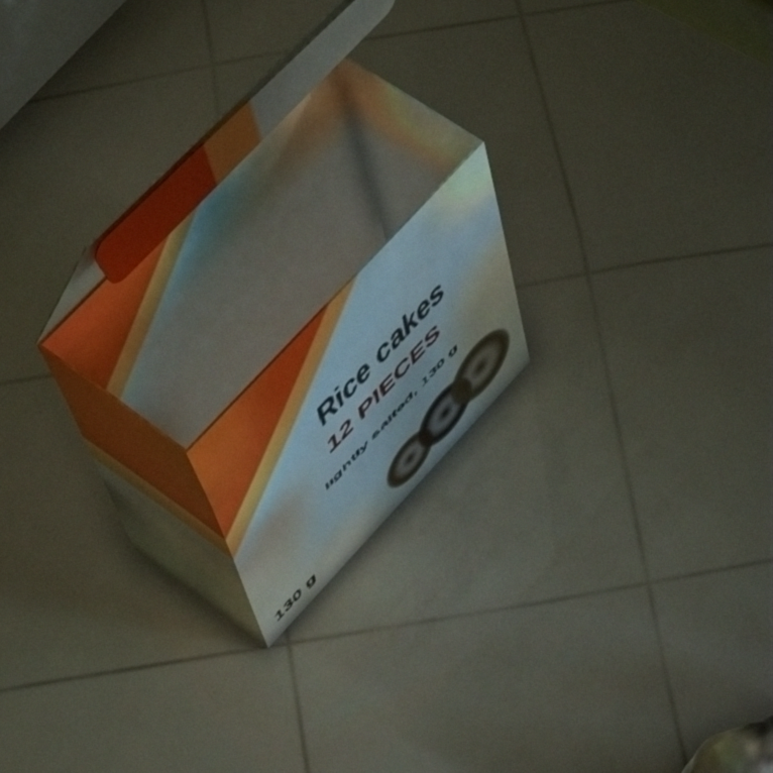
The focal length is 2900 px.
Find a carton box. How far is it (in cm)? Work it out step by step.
Pixel: (305, 383)
Edges: (118, 512), (466, 130)
Span in the image = sqrt((466 - 118)^2 + (512 - 130)^2) = 517 px
Real span: about 15.2 cm
Depth = focal length * real span / span in the image = 2900 * 15.2 / 517 = 85.3 cm
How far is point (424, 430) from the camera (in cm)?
86.6
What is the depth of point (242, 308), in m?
0.86
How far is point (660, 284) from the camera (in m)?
0.91
